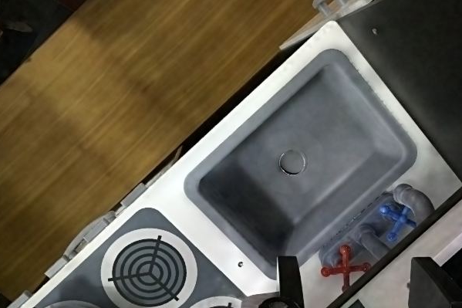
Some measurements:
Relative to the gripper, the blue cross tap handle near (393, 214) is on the right.
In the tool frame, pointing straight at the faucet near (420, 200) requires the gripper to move down.
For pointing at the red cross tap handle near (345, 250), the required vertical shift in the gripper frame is down.
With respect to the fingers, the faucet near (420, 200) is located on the right.
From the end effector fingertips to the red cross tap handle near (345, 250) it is 352 millimeters.
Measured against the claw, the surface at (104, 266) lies left.
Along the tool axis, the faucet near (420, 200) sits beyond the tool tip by 250 millimeters.
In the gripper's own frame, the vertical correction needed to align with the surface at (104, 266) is 142 millimeters down.
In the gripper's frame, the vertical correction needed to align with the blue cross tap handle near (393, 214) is 72 millimeters down.
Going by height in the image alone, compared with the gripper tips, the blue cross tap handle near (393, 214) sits higher.
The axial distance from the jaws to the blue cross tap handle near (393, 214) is 337 millimeters.
